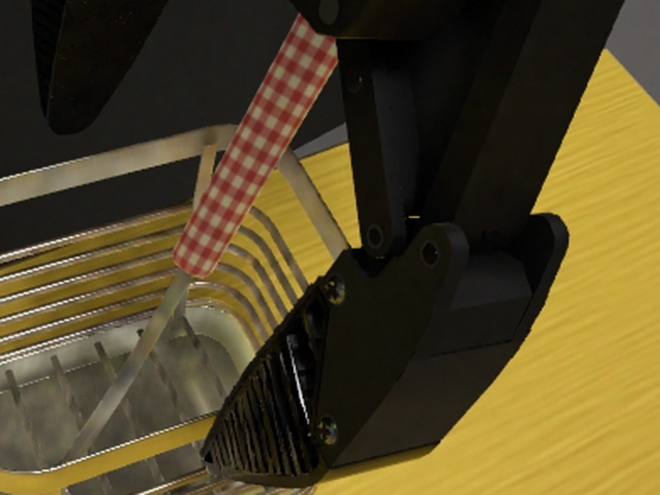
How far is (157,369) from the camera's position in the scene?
1.196ft

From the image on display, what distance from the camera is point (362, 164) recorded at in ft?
0.647

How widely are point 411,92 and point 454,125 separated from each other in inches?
0.44

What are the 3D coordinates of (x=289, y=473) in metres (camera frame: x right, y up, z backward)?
(-0.007, -0.041, -0.222)

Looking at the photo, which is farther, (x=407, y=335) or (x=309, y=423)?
(x=309, y=423)

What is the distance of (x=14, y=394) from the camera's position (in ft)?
1.148

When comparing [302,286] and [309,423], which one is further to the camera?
[302,286]

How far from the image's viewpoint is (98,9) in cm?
27.7

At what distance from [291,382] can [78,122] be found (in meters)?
0.116

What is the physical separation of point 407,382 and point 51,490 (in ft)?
0.312

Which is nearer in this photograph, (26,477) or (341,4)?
(341,4)

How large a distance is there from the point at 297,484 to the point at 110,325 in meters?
0.156

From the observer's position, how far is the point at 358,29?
0.580 feet

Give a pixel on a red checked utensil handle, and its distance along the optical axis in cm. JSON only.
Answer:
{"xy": [279, 125], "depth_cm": 29.8}

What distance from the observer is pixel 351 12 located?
0.574 ft

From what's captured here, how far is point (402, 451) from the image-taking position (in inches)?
8.72

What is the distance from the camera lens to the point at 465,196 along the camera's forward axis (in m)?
0.187

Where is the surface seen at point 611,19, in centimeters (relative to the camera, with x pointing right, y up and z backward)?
(4.1, 3.3, -18.2)
